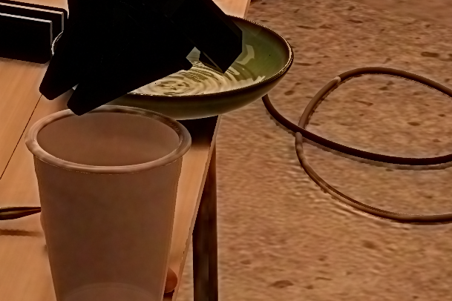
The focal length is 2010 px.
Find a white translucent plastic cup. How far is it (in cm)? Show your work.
Position in the image: (96, 227)
Opposite edges: (40, 205), (172, 229)
Span in the image = sqrt((172 - 40)^2 + (229 - 205)^2) = 134 px
Real span ≈ 8.4 cm
Distance = focal length * real span / span in the image = 2010 * 8.4 / 134 = 126.0 cm
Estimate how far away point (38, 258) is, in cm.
137.3
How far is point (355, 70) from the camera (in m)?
2.931
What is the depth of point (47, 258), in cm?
137.4
